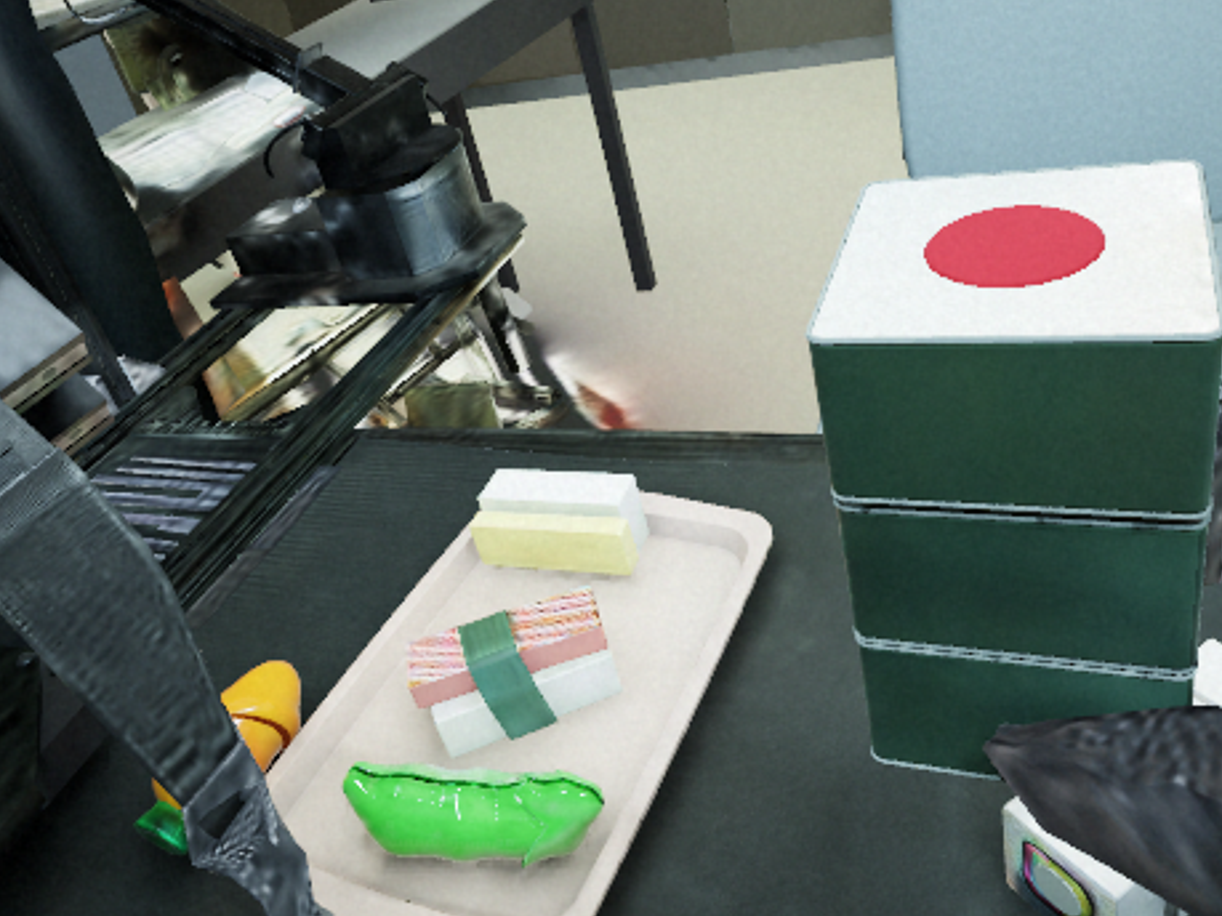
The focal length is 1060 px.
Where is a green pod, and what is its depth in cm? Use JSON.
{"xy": [480, 824], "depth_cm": 35.1}
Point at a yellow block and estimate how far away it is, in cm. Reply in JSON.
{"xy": [555, 552], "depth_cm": 47.4}
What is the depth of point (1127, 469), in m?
0.104
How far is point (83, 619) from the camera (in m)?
0.146
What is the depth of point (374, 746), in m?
0.421
